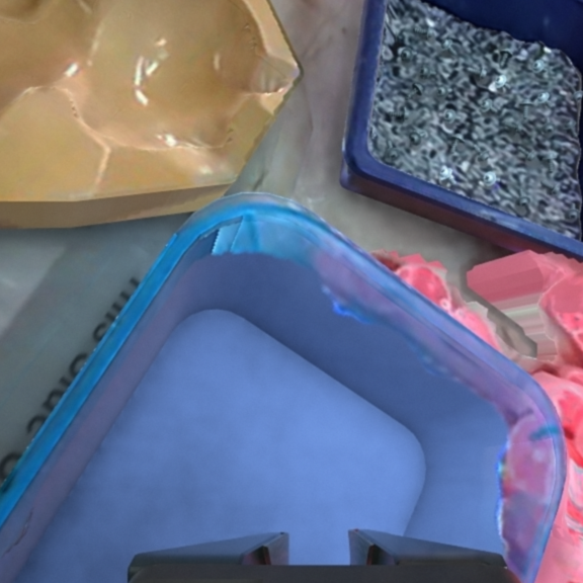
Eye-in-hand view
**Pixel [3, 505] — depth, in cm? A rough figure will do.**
17 centimeters

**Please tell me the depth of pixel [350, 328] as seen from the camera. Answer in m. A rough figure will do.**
0.24 meters

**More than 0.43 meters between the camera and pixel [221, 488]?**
no

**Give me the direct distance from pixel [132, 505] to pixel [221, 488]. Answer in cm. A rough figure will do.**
3 centimeters

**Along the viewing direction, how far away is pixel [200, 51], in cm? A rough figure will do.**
26 centimeters

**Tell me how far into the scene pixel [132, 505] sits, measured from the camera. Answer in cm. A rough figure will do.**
24 centimeters

